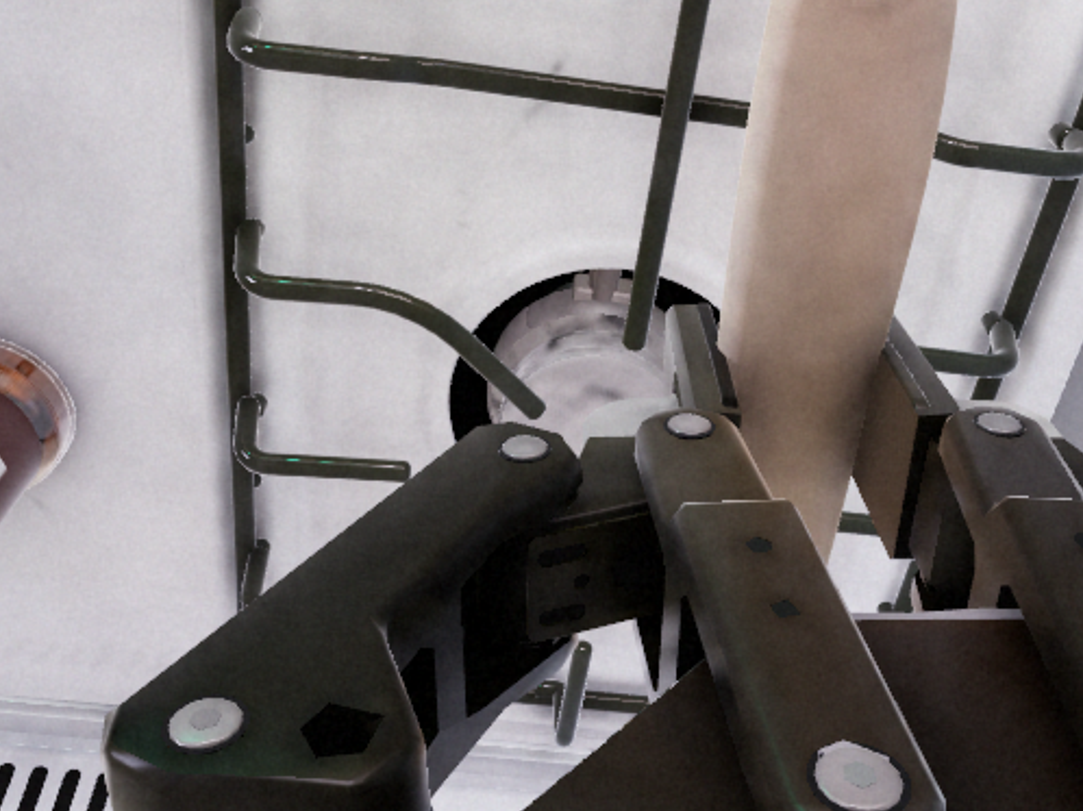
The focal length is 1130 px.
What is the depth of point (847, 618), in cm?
9.1
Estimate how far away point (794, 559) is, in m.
0.098
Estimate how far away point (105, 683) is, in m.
0.405
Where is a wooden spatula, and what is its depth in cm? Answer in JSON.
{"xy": [838, 151], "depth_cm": 13.2}
